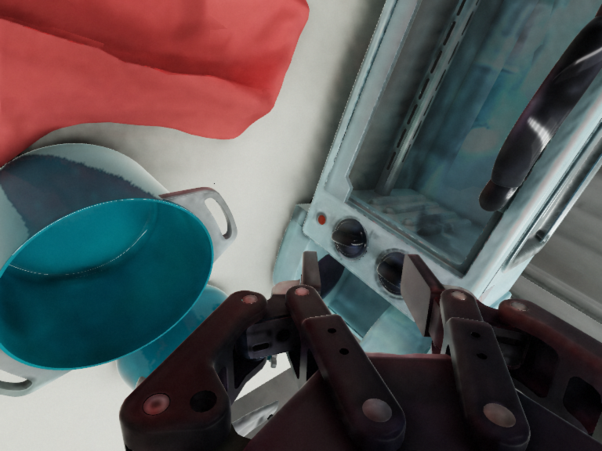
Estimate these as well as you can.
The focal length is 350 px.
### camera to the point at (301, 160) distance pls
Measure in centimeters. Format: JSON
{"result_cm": 36.2}

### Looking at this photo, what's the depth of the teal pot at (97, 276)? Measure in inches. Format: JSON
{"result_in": 10.4}

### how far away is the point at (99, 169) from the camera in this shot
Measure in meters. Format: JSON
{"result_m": 0.187}

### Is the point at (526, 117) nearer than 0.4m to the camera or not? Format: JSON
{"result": true}

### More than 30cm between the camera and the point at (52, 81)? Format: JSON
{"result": false}

